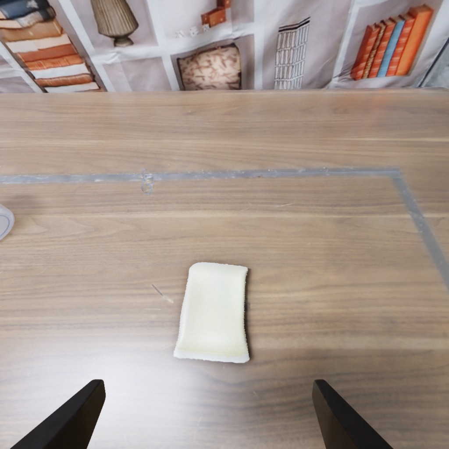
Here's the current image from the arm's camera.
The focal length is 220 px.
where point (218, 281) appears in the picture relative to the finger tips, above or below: above
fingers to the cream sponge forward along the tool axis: 0.157 m
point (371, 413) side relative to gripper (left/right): right
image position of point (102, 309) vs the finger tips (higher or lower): higher
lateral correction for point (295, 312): right
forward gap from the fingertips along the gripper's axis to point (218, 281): 0.175 m
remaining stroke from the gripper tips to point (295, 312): 0.163 m
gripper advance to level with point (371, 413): 0.098 m
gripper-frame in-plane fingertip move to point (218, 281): left by 0.001 m, then down by 0.041 m
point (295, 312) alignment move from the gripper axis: right by 0.093 m, then down by 0.077 m
